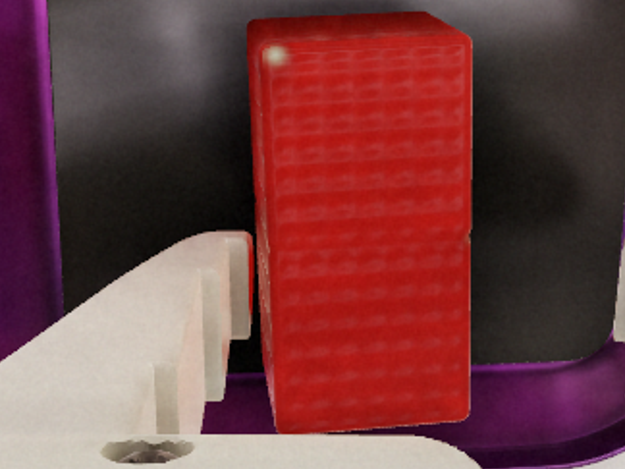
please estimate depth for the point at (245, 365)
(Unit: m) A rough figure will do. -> 0.14 m
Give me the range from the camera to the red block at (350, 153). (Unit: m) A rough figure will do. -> 0.11 m
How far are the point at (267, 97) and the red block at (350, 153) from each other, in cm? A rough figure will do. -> 1 cm
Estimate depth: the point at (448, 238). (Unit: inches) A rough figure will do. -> 4 in
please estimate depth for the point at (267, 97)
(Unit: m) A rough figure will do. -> 0.11 m
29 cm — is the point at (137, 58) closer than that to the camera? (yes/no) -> yes
